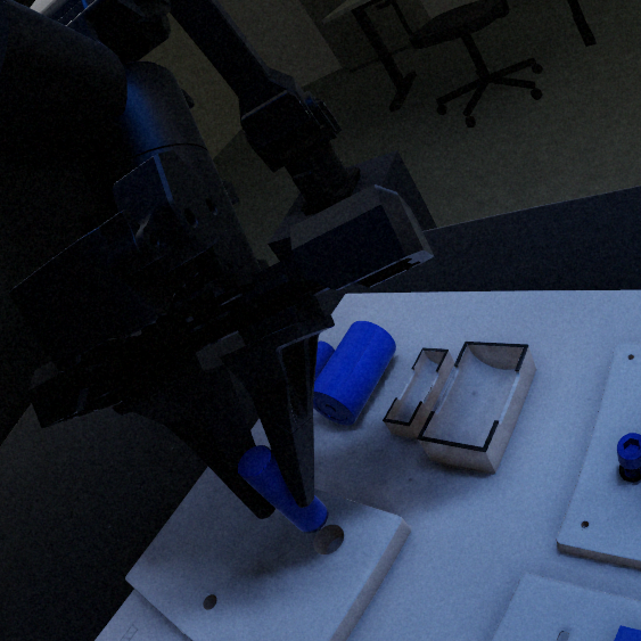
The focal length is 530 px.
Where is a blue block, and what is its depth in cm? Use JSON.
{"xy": [631, 640], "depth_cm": 11.7}
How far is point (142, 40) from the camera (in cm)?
22.5
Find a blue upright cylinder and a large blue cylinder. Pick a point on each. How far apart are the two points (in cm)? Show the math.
Blue upright cylinder: pixel (255, 470), depth: about 20.1 cm
Large blue cylinder: pixel (340, 395), depth: about 29.4 cm
Difference in the image plane: about 5.1 cm
Depth difference = 29.4 - 20.1 = 9.3 cm
Distance = sqrt(difference in the image plane^2 + depth difference^2) = sqrt(5.1^2 + 9.3^2) = 10.6 cm
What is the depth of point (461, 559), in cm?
20.4
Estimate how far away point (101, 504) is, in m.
0.41
